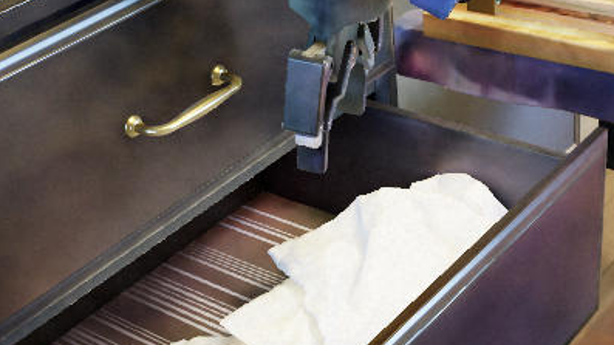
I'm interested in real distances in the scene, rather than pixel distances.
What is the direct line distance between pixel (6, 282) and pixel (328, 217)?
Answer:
About 49.4 cm apart.
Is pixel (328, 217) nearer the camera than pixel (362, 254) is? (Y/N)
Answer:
N
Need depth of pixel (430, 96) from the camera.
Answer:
Roughly 217.2 cm from the viewpoint.
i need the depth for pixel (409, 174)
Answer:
Roughly 114.7 cm.
